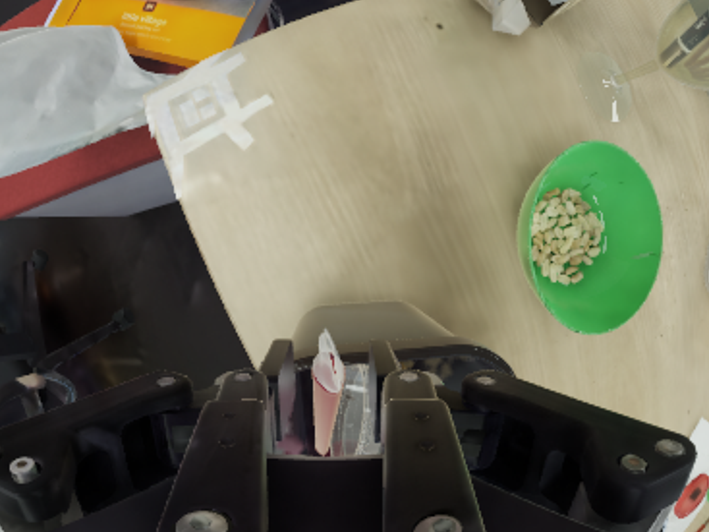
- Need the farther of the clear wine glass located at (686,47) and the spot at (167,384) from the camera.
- the clear wine glass located at (686,47)
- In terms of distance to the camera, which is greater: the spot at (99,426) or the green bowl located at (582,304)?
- the green bowl located at (582,304)
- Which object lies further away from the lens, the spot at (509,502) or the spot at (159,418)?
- the spot at (159,418)
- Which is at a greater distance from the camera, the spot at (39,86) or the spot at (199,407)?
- the spot at (39,86)
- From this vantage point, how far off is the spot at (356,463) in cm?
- 6 cm
